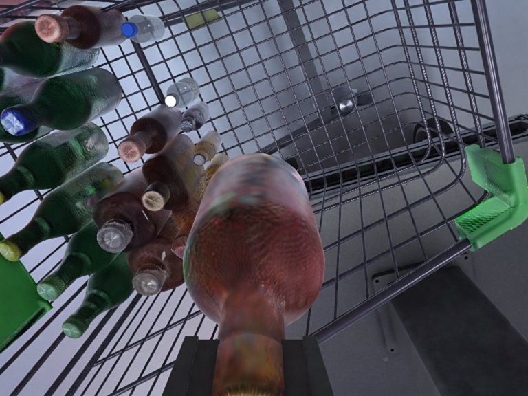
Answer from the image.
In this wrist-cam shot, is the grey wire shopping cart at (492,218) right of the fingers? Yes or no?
yes

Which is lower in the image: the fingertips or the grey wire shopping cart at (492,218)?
the fingertips

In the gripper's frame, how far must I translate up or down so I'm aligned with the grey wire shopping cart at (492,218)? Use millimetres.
down by 47 millimetres

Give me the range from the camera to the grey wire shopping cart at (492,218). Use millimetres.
391 millimetres

